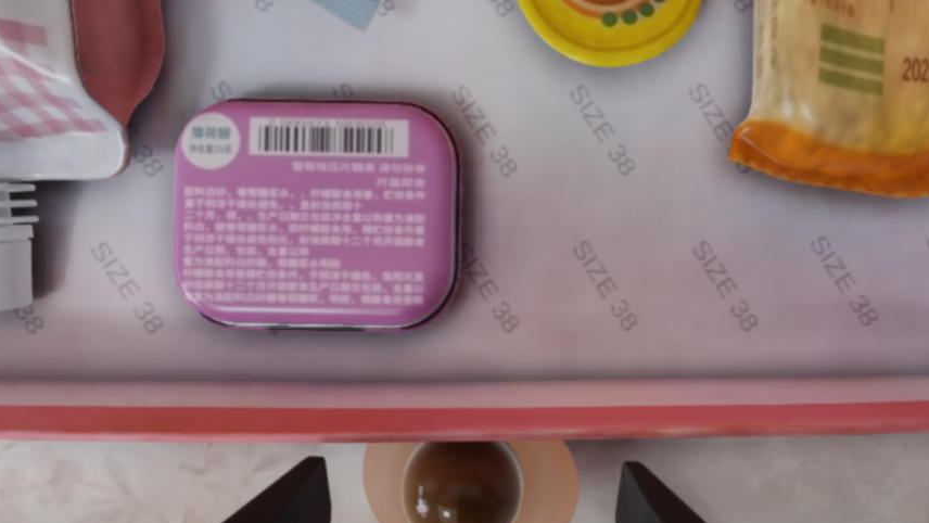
the purple mint tin width estimate ... 5.8 centimetres.
point-to-point distance the orange edged biscuit packet seen at (836, 119)–the purple mint tin seen at (282, 244) ... 11.1 centimetres.
